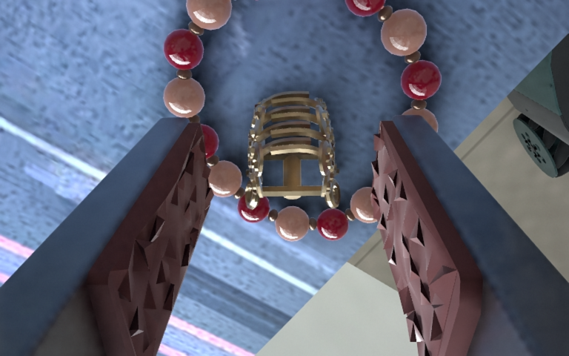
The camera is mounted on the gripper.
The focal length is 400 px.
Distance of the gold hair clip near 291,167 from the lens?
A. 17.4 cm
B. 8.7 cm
B. 8.7 cm
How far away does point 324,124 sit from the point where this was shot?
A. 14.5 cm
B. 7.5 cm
B. 7.5 cm
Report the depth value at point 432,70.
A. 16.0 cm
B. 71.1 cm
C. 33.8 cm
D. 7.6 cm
D. 7.6 cm
